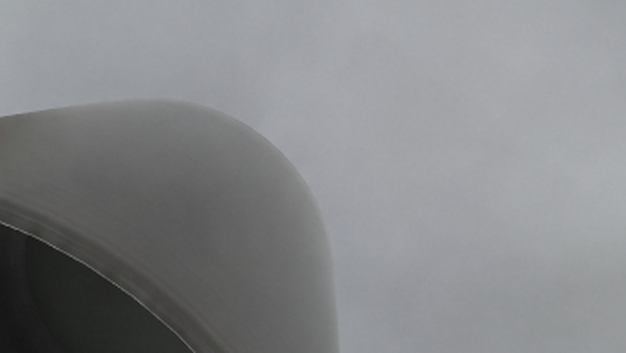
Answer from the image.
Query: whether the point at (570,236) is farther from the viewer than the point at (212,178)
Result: yes
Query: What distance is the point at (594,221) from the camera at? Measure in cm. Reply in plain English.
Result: The point at (594,221) is at a depth of 25.0cm.
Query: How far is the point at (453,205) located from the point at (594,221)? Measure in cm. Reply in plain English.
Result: The point at (594,221) lies at a distance from the point at (453,205) of about 3.3cm.
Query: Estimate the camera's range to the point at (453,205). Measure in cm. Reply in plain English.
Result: The scene depth at the point at (453,205) is 25.3cm.
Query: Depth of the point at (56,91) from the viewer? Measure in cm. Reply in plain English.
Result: From where the picture was taken, the point at (56,91) is about 26.5cm away.
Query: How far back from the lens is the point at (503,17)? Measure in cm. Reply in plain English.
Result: From where the picture was taken, the point at (503,17) is about 26.0cm away.
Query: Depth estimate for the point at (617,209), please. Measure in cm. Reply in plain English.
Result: From the viewpoint of this photo, the point at (617,209) is 25.0cm away.
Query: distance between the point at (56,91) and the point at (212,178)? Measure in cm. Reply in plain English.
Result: The distance of the point at (56,91) from the point at (212,178) is about 14.6cm.
